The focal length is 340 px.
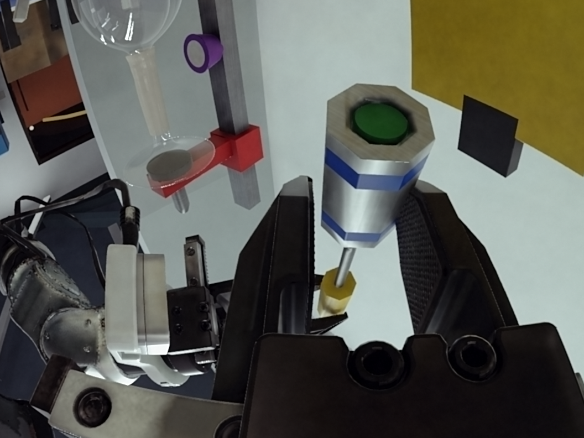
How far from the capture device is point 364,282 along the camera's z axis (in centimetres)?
117.8

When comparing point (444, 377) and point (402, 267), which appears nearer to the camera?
point (444, 377)

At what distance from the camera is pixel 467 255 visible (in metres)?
0.06

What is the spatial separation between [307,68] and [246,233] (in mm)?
732

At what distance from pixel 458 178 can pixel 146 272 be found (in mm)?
703

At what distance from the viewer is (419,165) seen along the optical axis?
0.07m

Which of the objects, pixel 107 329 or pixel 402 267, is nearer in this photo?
pixel 402 267

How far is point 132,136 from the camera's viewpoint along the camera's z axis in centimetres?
86.1

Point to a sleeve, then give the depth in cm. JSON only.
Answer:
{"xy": [353, 164], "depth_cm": 6.9}

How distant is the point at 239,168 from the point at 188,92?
2.500 feet

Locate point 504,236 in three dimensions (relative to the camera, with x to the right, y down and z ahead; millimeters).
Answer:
(468, 45, 647)

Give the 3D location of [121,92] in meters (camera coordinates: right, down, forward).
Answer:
(-0.452, -0.328, 0.775)

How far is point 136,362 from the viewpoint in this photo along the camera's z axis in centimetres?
15.1

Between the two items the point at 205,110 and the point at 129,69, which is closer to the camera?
the point at 129,69

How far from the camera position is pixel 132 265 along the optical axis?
12.9 cm

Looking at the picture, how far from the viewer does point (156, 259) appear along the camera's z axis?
0.14 m

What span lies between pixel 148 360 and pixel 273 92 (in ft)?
3.31

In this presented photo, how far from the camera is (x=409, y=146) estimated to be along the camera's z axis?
0.218 feet
